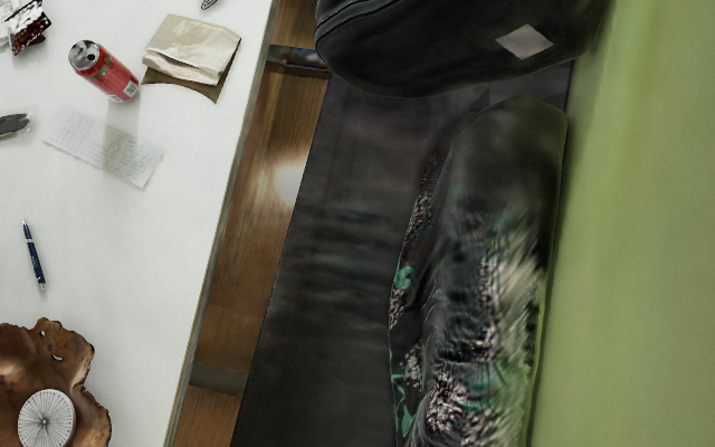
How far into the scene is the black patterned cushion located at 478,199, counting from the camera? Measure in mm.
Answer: 890
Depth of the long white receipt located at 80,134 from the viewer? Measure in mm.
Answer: 1010
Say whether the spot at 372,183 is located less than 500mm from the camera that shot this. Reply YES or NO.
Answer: NO
